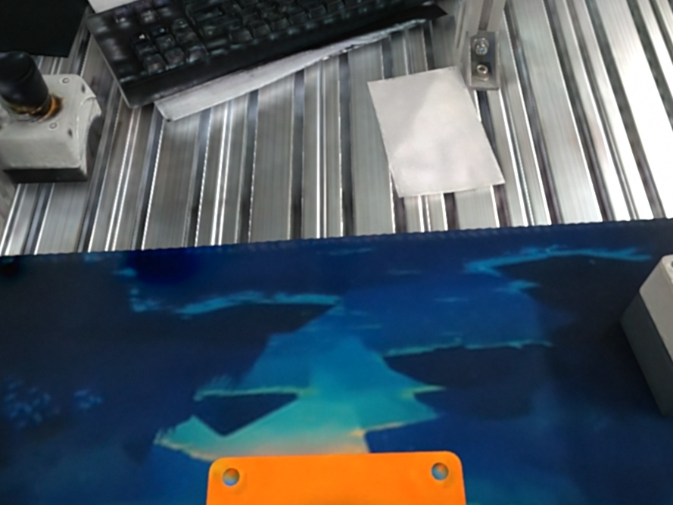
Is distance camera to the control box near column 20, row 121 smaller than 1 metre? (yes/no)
yes
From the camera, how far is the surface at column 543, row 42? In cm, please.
approx. 63.8 centimetres
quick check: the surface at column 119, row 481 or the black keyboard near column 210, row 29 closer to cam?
the surface at column 119, row 481
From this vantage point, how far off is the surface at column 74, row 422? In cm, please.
approx. 45.7 centimetres
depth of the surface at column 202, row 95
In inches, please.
approx. 23.7 inches
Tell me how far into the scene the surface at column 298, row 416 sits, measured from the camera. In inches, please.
approx. 17.9 inches
